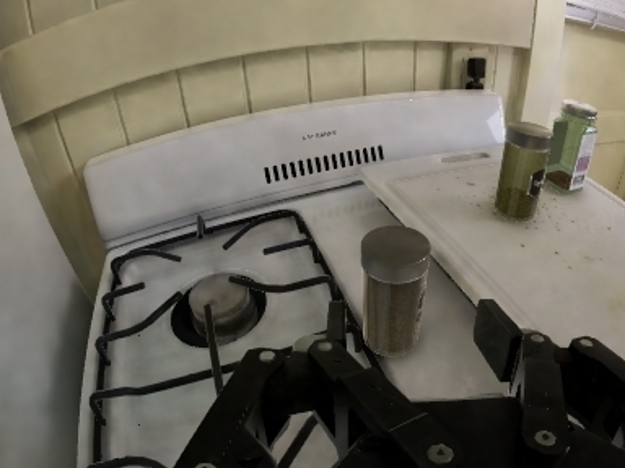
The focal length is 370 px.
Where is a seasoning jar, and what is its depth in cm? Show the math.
Location: (388, 299)
Opposite edges: (363, 311), (421, 316)
Size in pixels = sqrt((421 - 363)^2 + (316 - 311)^2) = 58 px
True size ≈ 4.0 cm
Distance from the camera = focal length * true size / size in pixels = 370 * 4.0 / 58 = 25.5 cm
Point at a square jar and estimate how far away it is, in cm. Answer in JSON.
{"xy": [567, 156], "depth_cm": 35.6}
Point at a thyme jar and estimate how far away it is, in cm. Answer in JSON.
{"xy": [515, 194], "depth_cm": 32.0}
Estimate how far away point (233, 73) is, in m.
0.404
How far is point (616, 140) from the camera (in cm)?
100.0
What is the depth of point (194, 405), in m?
0.273
